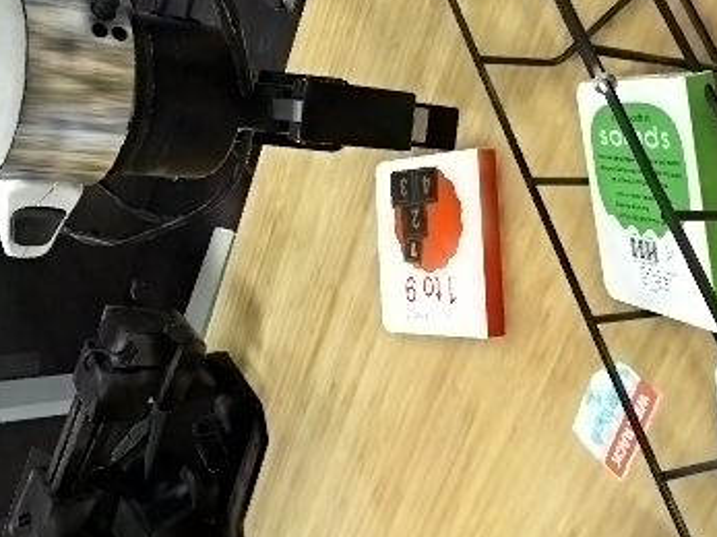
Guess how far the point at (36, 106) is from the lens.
0.427 meters
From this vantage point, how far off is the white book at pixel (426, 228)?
0.614 meters
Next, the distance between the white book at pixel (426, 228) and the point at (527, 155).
0.077 meters
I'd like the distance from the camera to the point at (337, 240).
0.712 meters
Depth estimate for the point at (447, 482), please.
0.634 meters
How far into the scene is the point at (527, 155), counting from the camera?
0.566 meters
